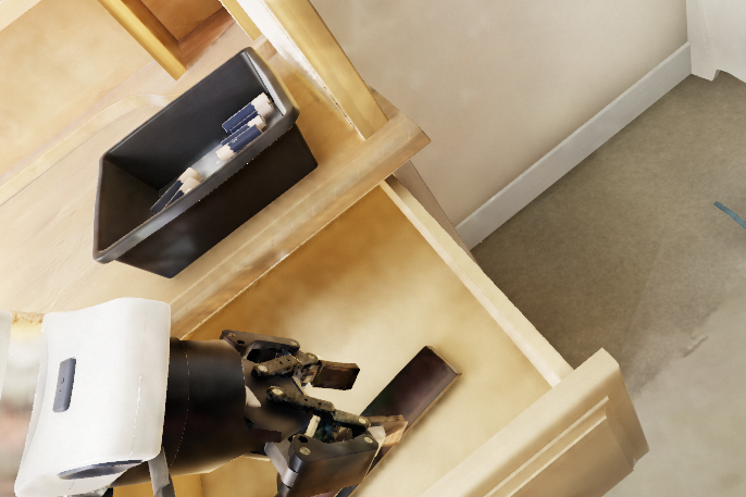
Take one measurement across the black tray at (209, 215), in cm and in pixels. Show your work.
True span ≈ 17.3 cm
Edges: (92, 250), (292, 97)
Span in pixels = sqrt((292 - 92)^2 + (250 - 97)^2) = 252 px
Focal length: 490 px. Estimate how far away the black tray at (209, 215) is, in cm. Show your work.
Distance from the camera = focal length * true span / span in pixels = 490 * 17.3 / 252 = 33.6 cm
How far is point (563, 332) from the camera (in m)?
1.070
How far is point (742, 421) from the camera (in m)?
0.840
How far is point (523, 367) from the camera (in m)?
0.389
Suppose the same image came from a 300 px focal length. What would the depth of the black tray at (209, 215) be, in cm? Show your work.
Distance from the camera = focal length * true span / span in pixels = 300 * 17.3 / 252 = 20.6 cm
